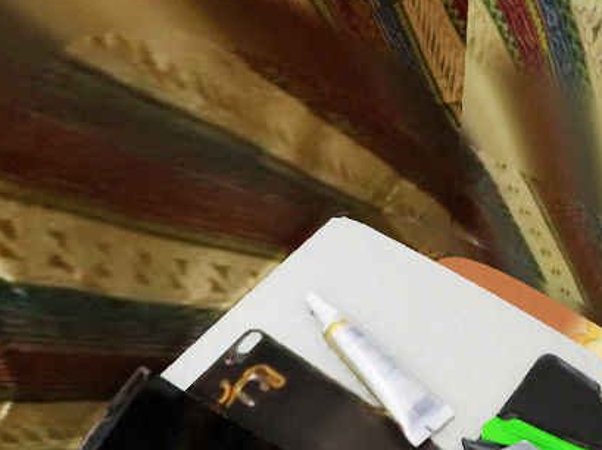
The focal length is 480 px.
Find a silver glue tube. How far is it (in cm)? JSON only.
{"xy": [377, 377], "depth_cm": 24.9}
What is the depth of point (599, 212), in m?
0.388
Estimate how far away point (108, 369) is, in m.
0.255
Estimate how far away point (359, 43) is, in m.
0.281
